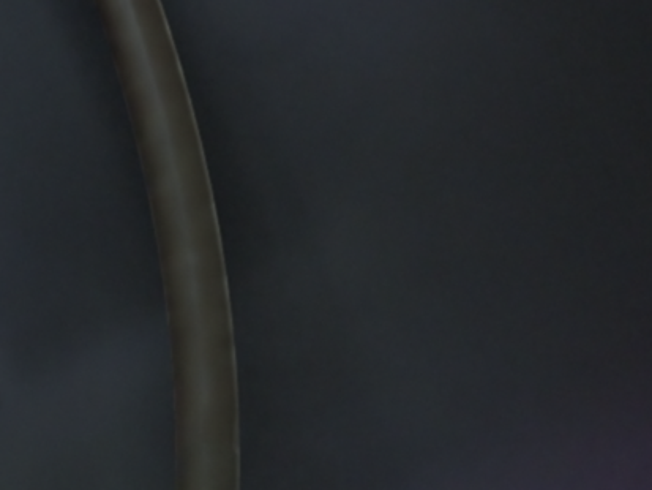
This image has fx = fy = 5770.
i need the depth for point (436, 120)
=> approximately 0.569 metres
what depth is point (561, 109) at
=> approximately 0.570 metres
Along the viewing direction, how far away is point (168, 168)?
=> approximately 0.516 metres
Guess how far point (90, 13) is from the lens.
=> approximately 0.569 metres
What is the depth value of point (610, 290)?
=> approximately 0.566 metres
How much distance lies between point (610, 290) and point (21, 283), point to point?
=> approximately 0.058 metres
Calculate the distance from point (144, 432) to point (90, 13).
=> approximately 0.042 metres
